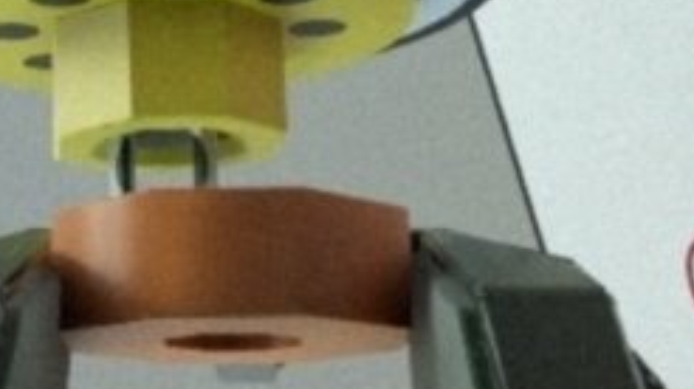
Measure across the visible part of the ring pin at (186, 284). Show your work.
Real size: about 2.2 cm
Opposite edges: (59, 284), (411, 284)
Size in pixels = 411 - 59 = 352 px
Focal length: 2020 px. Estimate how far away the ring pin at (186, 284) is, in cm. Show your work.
Depth = focal length * real size / size in pixels = 2020 * 2.2 / 352 = 12.6 cm
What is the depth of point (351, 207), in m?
0.126
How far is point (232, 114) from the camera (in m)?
0.188
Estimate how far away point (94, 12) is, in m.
0.192
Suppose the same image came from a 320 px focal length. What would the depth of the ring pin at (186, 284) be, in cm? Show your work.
Depth = focal length * real size / size in pixels = 320 * 2.2 / 352 = 2.0 cm
